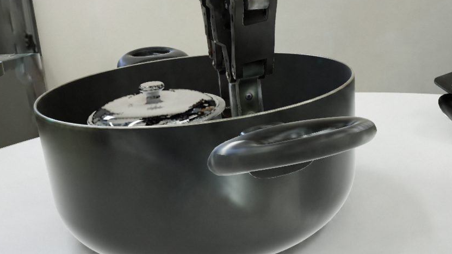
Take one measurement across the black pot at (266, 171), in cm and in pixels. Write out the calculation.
Physical size ~ 20.9 cm
Opposite edges: (43, 152), (355, 167)
Apparent size = sqrt((355 - 43)**2 + (167 - 152)**2) = 312 px
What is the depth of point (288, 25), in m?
1.536
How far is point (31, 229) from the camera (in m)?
0.372
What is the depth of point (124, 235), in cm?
27.7
